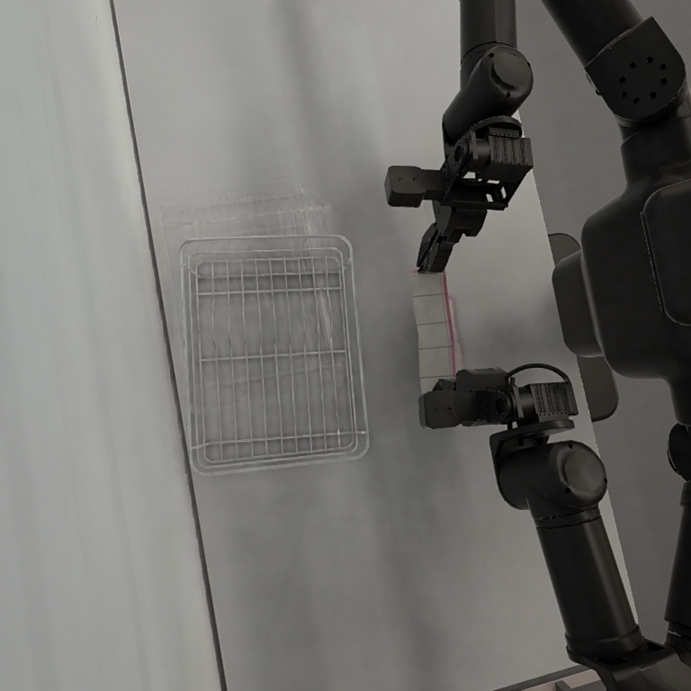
Guess how far point column 103, row 596 is from the lens. 458 millimeters from the camera.
Depth to point column 351, row 572, please. Maybe 1012 millimeters.
How far from the camera would you say point column 237, row 257 is? The camera is 1053 millimeters from point column 237, row 257.
the camera and point column 327, row 210 less than 2000 millimeters apart? yes
Is point column 544, row 656 at less than 1700 millimeters from the camera? yes
Camera distance of point column 223, row 201? Roughly 1062 millimeters.
What's the range from the camera to point column 311, row 255? It's 1075 millimeters away.
